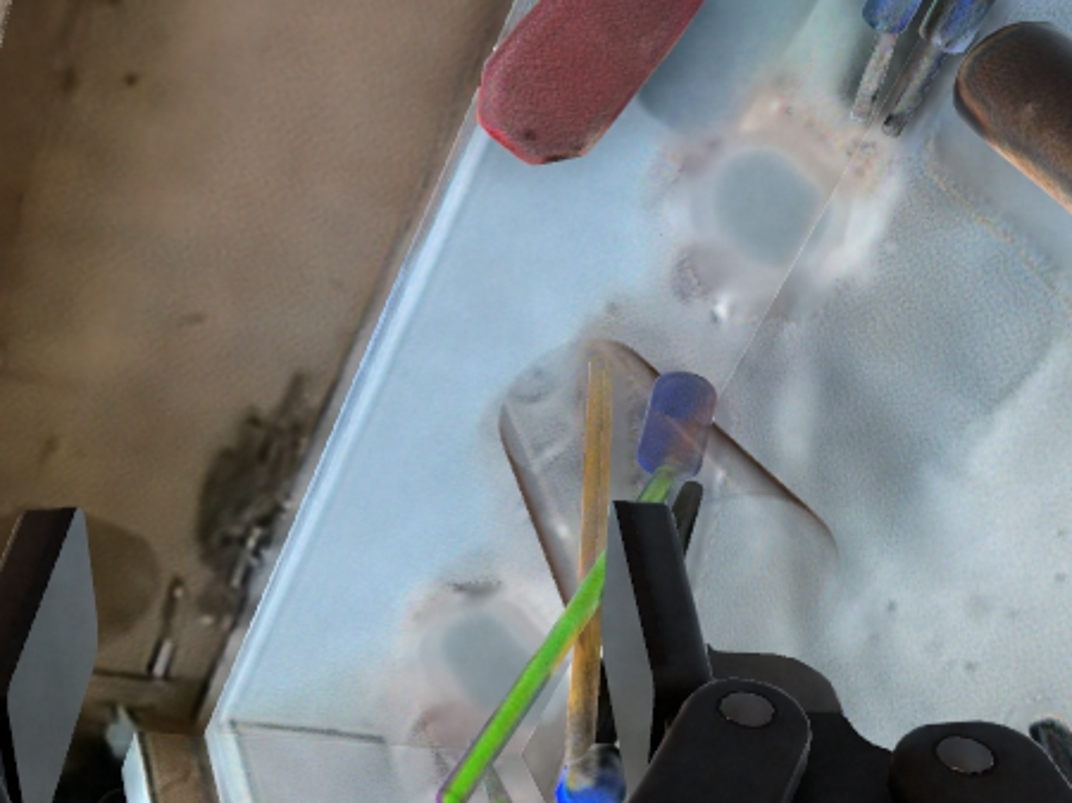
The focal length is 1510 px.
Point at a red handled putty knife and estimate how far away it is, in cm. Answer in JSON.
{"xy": [556, 75], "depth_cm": 36.6}
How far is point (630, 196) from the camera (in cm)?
41.4
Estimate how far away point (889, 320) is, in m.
0.402
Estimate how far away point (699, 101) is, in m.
0.403
